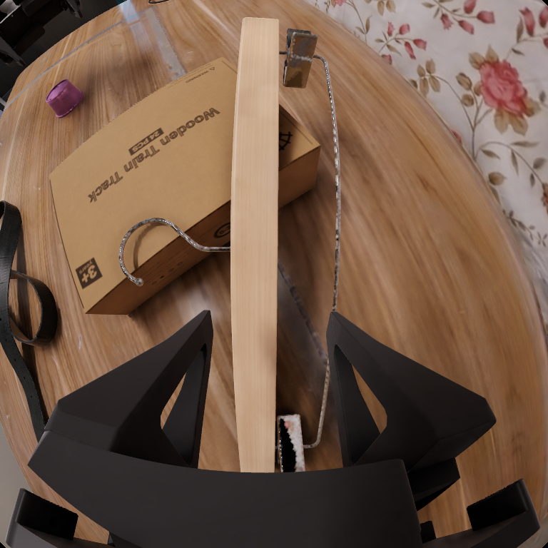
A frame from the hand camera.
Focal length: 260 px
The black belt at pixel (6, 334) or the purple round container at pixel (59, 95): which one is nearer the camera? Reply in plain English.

The black belt is closest.

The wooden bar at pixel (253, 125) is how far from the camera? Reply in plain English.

About 142 mm from the camera.

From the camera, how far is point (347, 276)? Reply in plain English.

Approximately 211 mm.

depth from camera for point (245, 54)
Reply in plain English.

It's 135 mm away.

